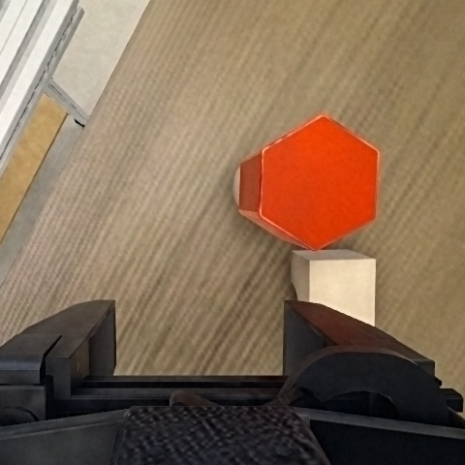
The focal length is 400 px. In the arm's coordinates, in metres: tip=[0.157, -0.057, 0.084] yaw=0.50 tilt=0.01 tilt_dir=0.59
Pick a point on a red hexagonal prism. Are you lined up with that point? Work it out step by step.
Red hexagonal prism: pixel (286, 190)
Going straight down, the gripper lands at: (188, 282)
Error right in the picture ≈ 0.029 m
Error up in the picture ≈ 0.046 m
Picture right, in the arm's axes = (cos(yaw), sin(yaw)) = (cos(0.50), sin(0.50)) = (0.878, 0.479)
Picture up, in the arm's axes = (-sin(yaw), cos(yaw)) = (-0.479, 0.878)
Move = error right × picture right + error up × picture up = 0.029 × (0.878, 0.479) + 0.046 × (-0.479, 0.878) = (0.003, 0.054) m
New position = tip + move = (0.157, -0.057) + (0.003, 0.054) = (0.160, -0.003) m
Distance to move = √(0.003² + 0.054²) = 0.054 m
Lined up (within 0.02 m)? 0.054 ≥ 0.02, so no
